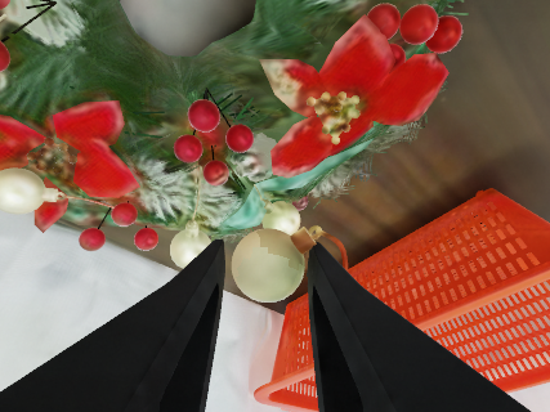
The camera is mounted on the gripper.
How much distance lies between the gold ornament ball near <264, 258> and the red flower near <95, 128>, point to point? -> 116 millimeters
Estimate how far from the lens pixel <202, 104> is. -> 137 millimeters
how far is pixel <434, 242> from pixel <199, 381> in real life -> 262 millimeters
